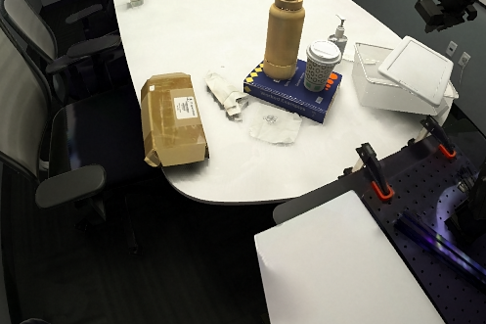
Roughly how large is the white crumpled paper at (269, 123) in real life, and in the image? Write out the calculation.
True size ≈ 12.2 cm
Endpoints: (252, 119), (298, 131)
Size in the image = √((298 - 252)² + (131 - 119)²) = 48 px
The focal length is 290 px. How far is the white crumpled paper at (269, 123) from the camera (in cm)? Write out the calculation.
Depth = focal length · true size / size in the image = 290 · 12.2 / 48 = 73.7 cm
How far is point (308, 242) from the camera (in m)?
0.407
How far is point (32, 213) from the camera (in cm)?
115.6
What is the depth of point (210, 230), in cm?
128.8
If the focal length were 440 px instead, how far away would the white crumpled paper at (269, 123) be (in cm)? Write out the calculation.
Depth = focal length · true size / size in the image = 440 · 12.2 / 48 = 111.8 cm
